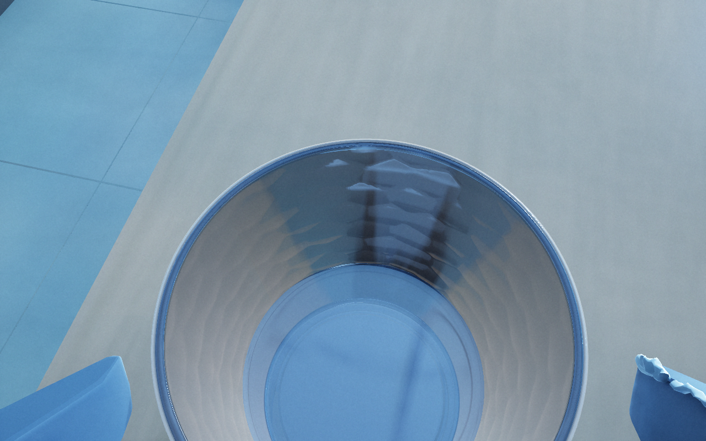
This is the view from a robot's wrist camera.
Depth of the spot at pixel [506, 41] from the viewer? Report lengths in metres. 0.262
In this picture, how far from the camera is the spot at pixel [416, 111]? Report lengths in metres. 0.237
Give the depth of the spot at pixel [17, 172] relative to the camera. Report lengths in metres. 1.126
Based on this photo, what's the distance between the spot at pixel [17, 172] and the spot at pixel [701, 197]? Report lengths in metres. 1.326
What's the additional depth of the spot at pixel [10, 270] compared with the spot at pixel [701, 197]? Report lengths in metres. 0.790
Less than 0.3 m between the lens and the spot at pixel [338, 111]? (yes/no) yes
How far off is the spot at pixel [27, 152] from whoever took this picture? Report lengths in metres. 1.154
